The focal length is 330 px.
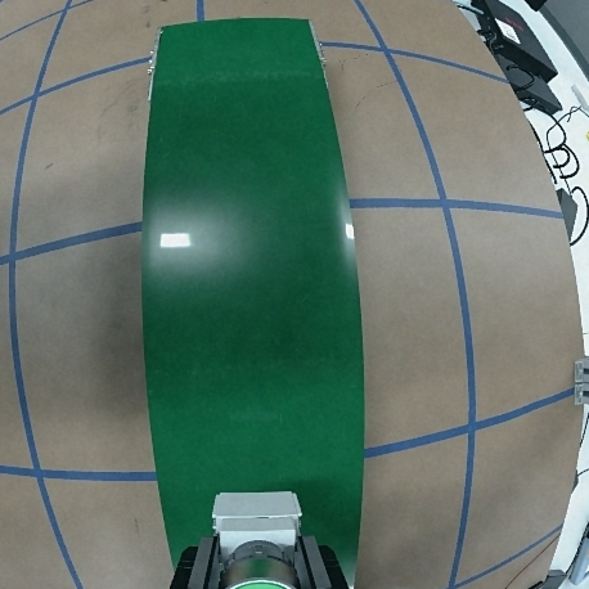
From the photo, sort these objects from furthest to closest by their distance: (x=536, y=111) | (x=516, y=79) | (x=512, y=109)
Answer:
(x=536, y=111)
(x=516, y=79)
(x=512, y=109)

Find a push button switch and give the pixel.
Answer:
(271, 553)

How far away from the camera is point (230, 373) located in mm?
211

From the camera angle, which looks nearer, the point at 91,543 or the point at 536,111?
the point at 91,543

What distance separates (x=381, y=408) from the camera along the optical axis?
292 mm

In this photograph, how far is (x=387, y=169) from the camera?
327mm

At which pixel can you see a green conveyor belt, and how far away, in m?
(260, 162), 0.235 m

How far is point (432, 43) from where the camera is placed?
38.0 cm

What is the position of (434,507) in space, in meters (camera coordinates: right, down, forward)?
(0.164, 0.227, 0.286)

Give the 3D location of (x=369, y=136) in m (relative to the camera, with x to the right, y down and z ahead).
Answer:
(0.087, -0.175, 0.330)

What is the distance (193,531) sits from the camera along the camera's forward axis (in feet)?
0.620

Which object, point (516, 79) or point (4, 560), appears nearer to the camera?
point (4, 560)

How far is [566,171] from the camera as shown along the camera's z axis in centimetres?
49.2

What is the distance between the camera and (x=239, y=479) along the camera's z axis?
202mm

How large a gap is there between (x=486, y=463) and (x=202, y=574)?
0.357m

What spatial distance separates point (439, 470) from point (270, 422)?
0.710 feet

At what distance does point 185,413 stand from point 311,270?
131 mm

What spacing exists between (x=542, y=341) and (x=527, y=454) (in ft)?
0.472

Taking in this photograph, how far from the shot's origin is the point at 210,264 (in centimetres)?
21.9
